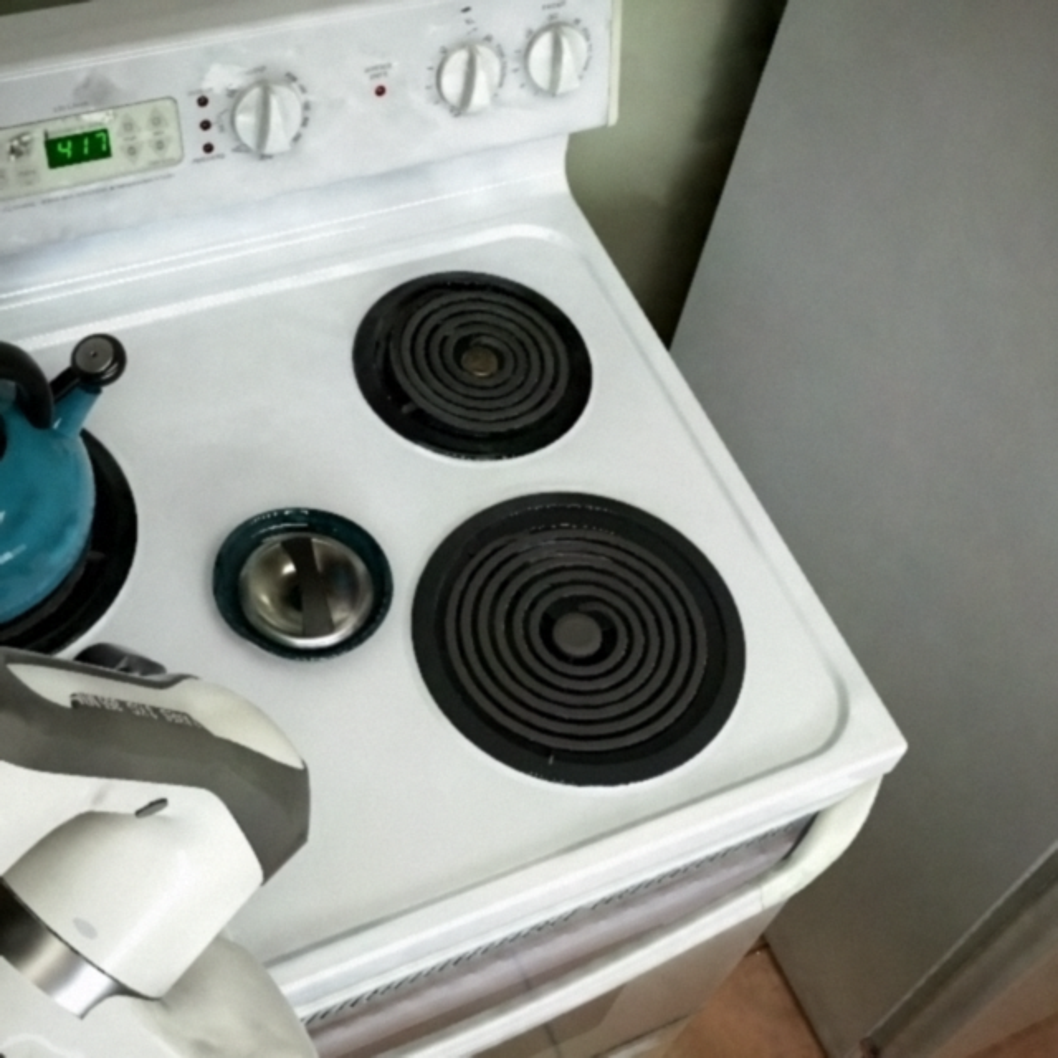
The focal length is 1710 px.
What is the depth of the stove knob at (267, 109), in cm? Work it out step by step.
Physical size ~ 5.2 cm
Edge pixels: (254, 150), (277, 81)
Size in pixels = sqrt((277 - 254)**2 + (150 - 81)**2) = 73 px
Distance = focal length * physical size / size in pixels = 1710 * 5.2 / 73 = 121.8 cm
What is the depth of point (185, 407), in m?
1.30
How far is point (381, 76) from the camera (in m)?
1.26
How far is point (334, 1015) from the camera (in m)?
1.15
